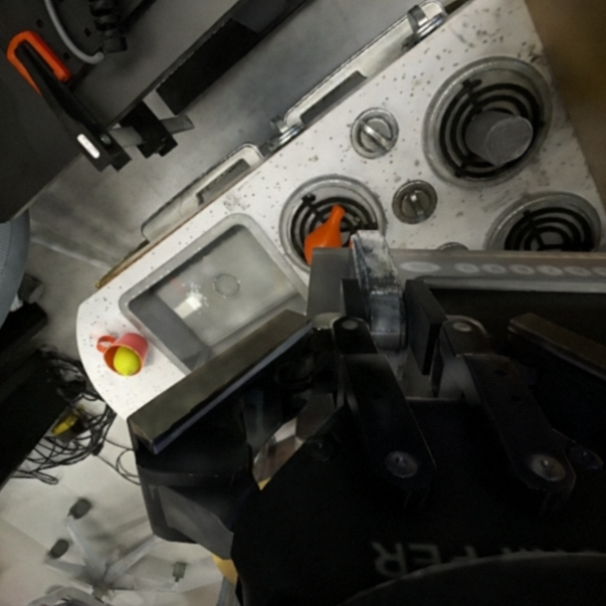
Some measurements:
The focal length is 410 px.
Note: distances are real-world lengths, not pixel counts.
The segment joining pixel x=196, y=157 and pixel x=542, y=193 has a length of eighty-one centimetres.
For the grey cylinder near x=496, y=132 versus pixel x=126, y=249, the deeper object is pixel x=126, y=249.
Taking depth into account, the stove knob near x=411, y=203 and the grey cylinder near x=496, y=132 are twelve centimetres apart.
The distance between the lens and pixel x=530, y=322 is twelve centimetres.
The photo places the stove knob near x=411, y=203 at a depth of forty-nine centimetres.
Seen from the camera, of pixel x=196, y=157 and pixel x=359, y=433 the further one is pixel x=196, y=157.
